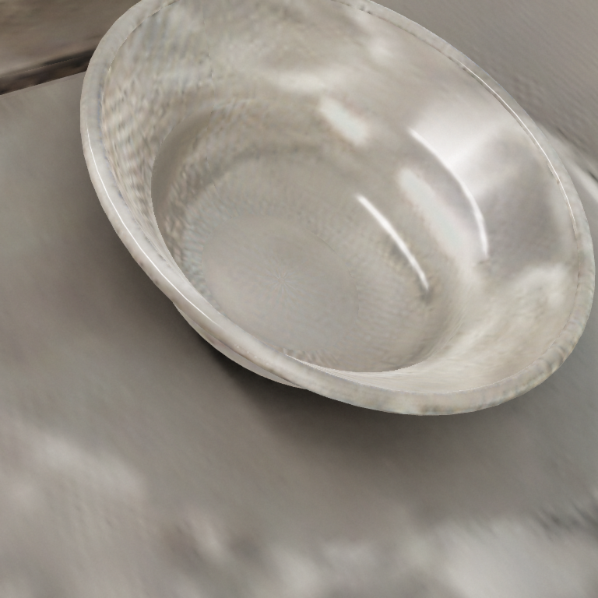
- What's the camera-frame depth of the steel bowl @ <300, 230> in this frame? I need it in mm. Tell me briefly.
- The camera is 484 millimetres from the steel bowl @ <300, 230>.
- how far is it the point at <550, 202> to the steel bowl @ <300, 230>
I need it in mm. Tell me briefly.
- Close to 64 millimetres.
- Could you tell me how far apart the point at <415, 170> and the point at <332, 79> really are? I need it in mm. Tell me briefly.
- Best guess: 32 millimetres.
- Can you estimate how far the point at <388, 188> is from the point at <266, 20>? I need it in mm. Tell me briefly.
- approx 55 millimetres
